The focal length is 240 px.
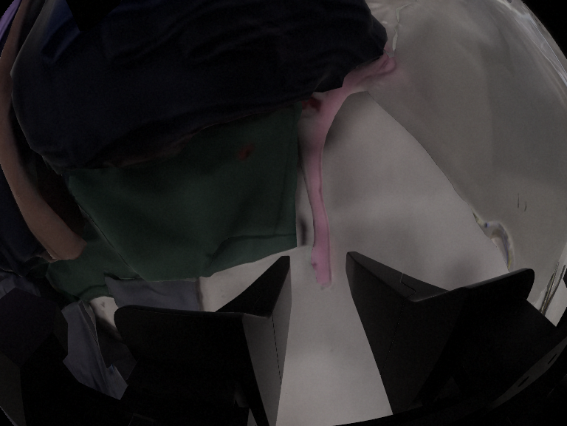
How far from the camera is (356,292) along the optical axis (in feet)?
0.30

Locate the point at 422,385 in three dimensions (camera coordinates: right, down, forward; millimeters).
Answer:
(36, 45, 43)

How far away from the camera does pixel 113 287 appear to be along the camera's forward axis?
0.424 feet

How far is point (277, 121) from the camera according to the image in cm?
11.0

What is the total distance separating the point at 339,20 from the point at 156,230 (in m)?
0.13

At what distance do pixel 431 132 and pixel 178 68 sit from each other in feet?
0.49

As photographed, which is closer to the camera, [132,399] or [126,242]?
[132,399]

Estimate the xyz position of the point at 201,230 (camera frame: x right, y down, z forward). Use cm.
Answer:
(-4.2, 0.9, 11.6)

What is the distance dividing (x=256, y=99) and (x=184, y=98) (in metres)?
0.03

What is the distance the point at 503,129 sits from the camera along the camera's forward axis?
0.408ft

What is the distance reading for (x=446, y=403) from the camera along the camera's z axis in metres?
0.03

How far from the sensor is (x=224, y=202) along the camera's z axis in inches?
4.53

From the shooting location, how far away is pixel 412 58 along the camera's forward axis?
0.400 feet

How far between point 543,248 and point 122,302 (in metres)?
0.40

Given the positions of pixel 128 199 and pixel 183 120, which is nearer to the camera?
pixel 183 120

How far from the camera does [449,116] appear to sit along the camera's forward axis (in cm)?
12.7
